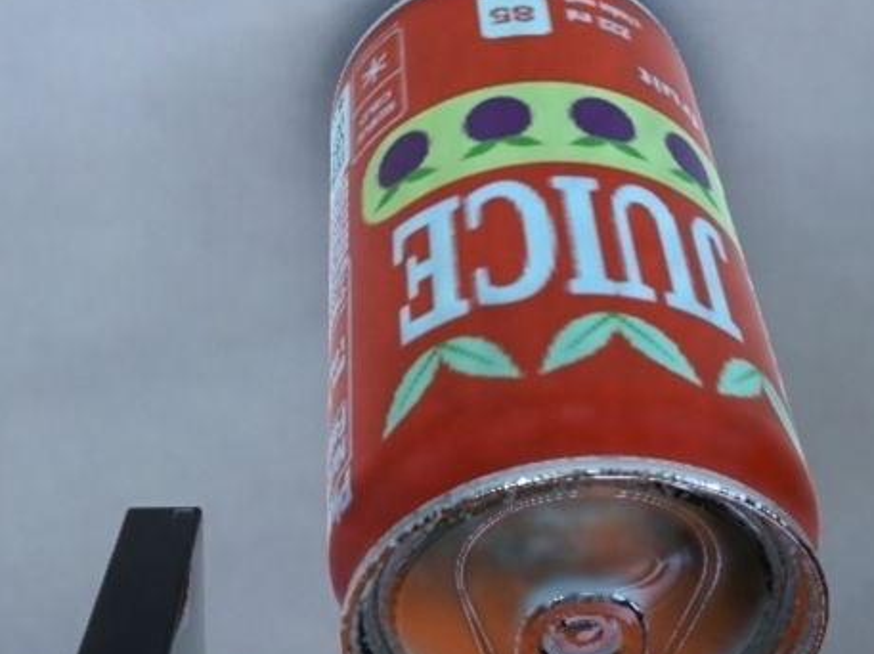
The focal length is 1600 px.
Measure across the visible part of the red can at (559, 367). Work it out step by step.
Physical span ≈ 5.2 cm
Endpoints: (329, 396), (768, 341)
Span in pixels = √((768 - 329)² + (396 - 341)²) = 442 px
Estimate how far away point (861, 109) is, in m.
0.259
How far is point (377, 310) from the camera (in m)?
0.191
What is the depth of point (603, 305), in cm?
17.6
